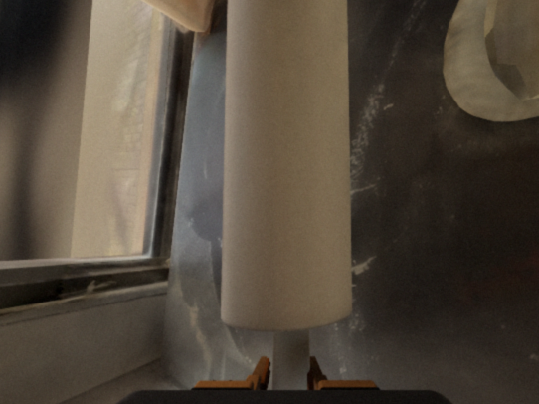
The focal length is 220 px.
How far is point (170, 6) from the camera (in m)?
0.287
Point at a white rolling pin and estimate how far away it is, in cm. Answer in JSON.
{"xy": [308, 211], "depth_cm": 12.9}
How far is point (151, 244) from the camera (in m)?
0.395
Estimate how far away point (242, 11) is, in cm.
13.8
